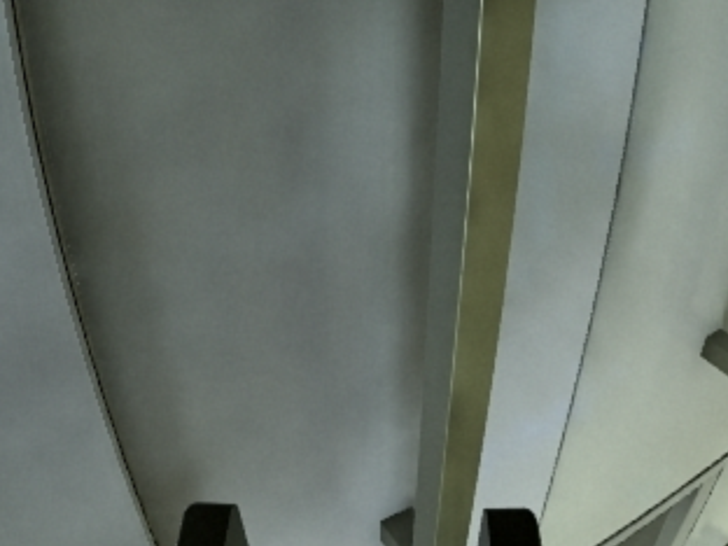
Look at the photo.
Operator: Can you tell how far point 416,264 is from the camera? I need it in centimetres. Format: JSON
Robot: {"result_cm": 17.8}
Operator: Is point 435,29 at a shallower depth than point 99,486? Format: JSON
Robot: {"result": false}
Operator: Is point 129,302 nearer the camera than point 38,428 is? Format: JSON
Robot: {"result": false}
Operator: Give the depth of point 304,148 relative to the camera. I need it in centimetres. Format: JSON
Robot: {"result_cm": 14.5}
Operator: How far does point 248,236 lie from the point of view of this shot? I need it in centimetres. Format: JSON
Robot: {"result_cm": 14.9}
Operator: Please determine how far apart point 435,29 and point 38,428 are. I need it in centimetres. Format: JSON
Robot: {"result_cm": 11.3}
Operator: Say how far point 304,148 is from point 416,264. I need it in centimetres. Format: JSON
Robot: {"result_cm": 4.8}
